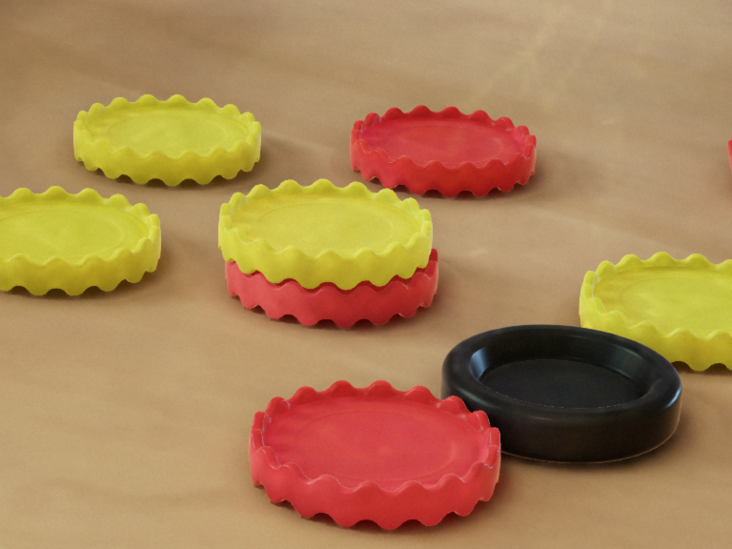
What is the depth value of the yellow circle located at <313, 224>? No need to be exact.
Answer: The depth is 15 in.
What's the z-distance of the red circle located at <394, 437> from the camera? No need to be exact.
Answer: Estimated at 13 in.
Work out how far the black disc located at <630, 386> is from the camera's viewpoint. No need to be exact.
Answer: It's roughly 13 in from the lens.
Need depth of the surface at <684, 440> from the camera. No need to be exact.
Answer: Somewhere near 13 in.
